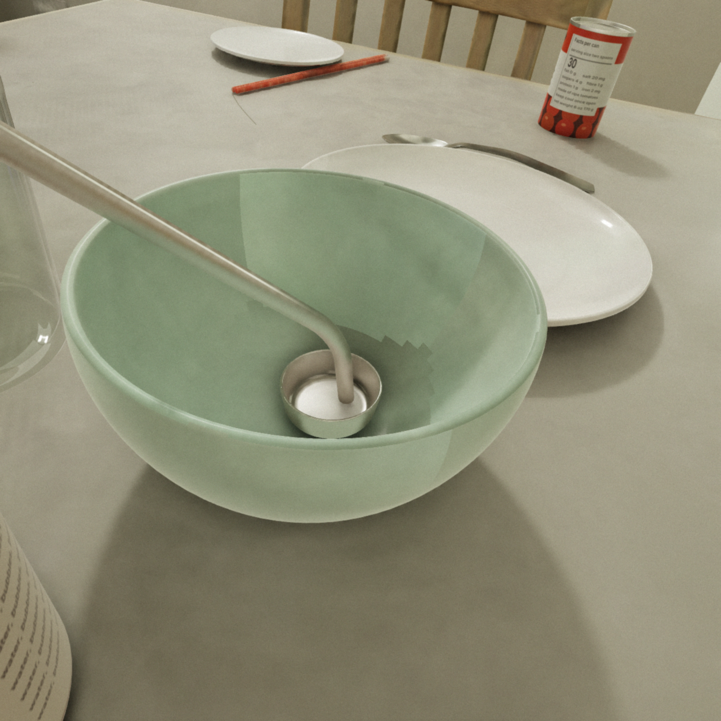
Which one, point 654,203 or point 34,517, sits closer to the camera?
point 34,517

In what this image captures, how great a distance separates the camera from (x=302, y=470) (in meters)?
0.12

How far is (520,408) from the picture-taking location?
0.23 meters

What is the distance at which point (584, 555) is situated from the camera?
183 mm

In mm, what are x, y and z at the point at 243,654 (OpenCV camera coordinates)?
(-32, 79, 148)

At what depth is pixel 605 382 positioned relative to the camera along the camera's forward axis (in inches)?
9.84

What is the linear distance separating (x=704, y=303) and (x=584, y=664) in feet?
0.77

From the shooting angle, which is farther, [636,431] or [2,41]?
[2,41]

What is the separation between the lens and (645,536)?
0.627 feet

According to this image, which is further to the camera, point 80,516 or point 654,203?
point 654,203

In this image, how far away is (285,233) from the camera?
22.4 centimetres

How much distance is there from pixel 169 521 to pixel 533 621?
11.5cm

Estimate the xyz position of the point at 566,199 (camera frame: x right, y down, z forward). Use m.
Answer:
(0.137, -0.108, 0.367)

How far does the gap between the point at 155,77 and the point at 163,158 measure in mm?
173

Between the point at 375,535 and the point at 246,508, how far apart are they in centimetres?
6.0

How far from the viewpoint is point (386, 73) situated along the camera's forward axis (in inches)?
23.01

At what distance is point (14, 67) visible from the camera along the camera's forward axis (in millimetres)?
462
